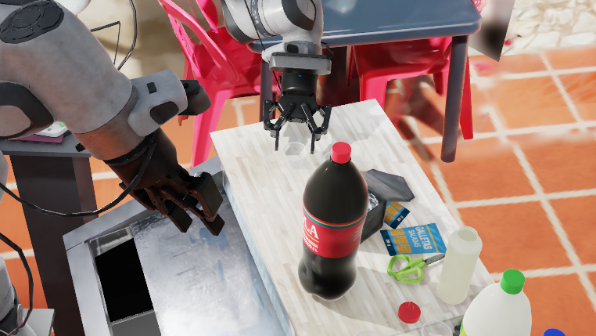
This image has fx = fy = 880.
> At what distance from the camera does the cream squeeze bottle at (468, 243) appear in feet? Answer in JSON.
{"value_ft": 4.8}
> Camera distance of the dark cola bottle at (324, 229) in feet? Answer in JSON.
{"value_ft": 4.6}
> Which would the camera see as farther away: the blue cracker packet at (427, 242) or point (80, 70)? Answer in JSON.
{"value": "blue cracker packet at (427, 242)"}
> How far from the cream squeeze bottle at (468, 243) is the dark cola bottle at (324, 229) in feet? Answer in JSON.
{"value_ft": 0.8}
> Give me the depth of point (370, 203). Answer in feet. Answer in JSON.
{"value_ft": 5.4}
> How far is point (370, 203) to the blue cracker packet at (427, 242) in feet? Answer in JSON.
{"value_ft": 0.4}
